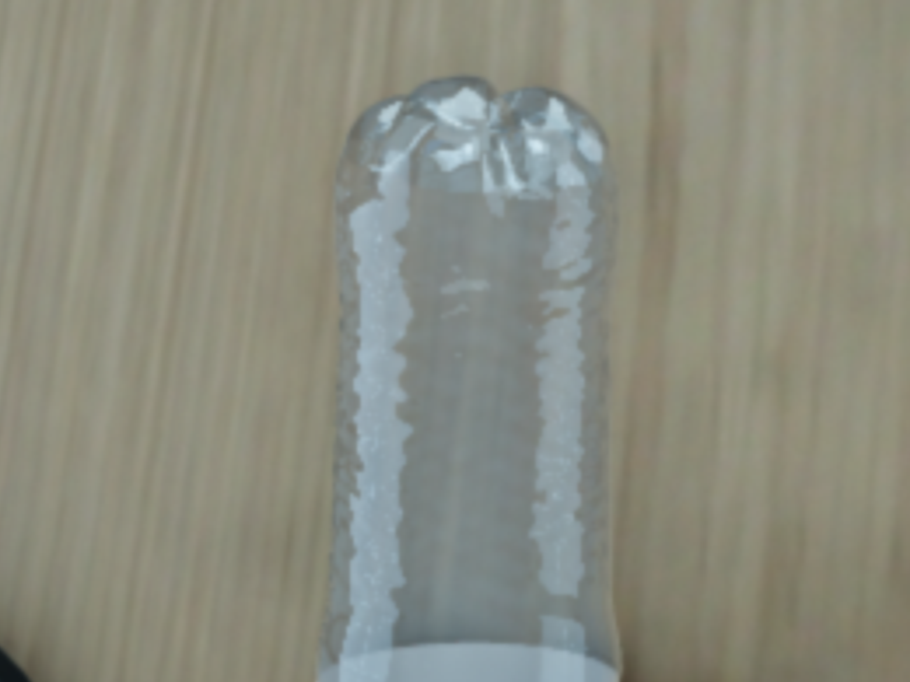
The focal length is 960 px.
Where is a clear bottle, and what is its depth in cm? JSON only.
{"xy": [463, 669], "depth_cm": 17.6}
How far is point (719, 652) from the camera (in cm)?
22.3
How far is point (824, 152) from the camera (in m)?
0.23
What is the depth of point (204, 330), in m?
0.27
